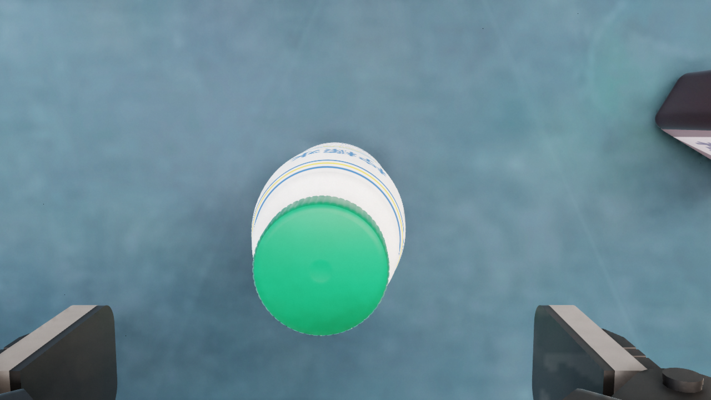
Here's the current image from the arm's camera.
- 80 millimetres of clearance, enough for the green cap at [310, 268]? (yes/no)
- Yes.
